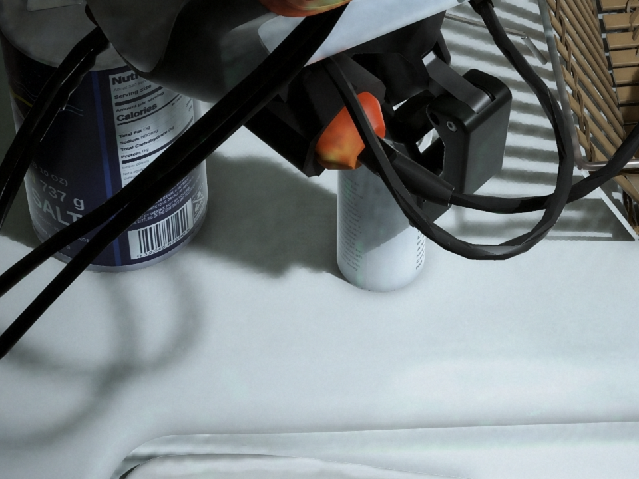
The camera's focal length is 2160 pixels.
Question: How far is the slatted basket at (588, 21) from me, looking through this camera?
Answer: 106.1 cm

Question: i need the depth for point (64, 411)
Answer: 96.2 cm

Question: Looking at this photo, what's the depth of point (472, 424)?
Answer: 96.9 cm

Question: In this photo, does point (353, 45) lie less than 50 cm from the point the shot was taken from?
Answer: no

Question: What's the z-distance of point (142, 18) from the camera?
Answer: 63.5 cm

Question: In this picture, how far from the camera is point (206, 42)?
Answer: 62.0 cm

